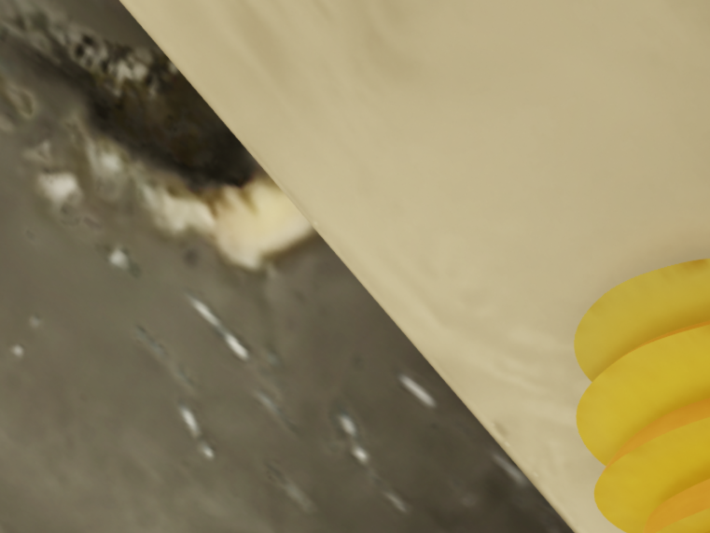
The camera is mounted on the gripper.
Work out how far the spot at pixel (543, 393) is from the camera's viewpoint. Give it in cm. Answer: About 24.1cm from the camera.
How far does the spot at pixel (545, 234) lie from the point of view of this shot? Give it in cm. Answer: Its depth is about 22.1cm.
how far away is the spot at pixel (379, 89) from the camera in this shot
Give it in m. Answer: I'd say 0.215m.
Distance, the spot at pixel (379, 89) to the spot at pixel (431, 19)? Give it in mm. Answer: Just about 18mm.
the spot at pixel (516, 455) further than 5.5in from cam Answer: Yes
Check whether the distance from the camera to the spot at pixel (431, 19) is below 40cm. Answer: Yes
